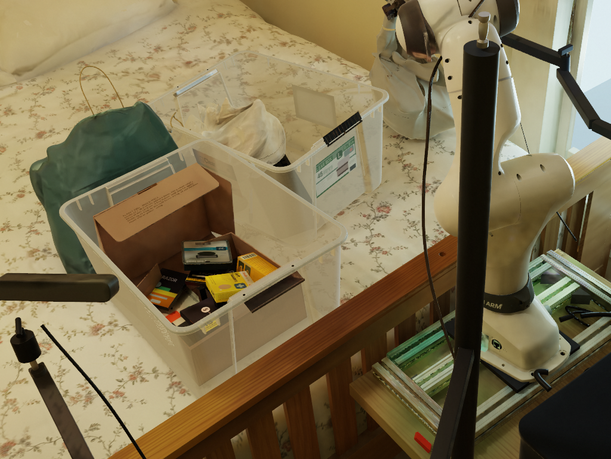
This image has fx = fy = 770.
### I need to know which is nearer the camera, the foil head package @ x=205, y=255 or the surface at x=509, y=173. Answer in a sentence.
The surface at x=509, y=173 is nearer the lens.

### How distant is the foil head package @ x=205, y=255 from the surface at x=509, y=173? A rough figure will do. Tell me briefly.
Estimated: 71 centimetres.

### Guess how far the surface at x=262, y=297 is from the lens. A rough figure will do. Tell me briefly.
Roughly 136 centimetres.

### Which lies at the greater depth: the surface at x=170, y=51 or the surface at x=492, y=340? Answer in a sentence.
The more distant is the surface at x=170, y=51.

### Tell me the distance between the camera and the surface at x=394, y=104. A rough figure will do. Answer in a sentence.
Its depth is about 197 centimetres.

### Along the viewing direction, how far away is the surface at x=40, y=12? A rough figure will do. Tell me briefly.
Approximately 264 centimetres.

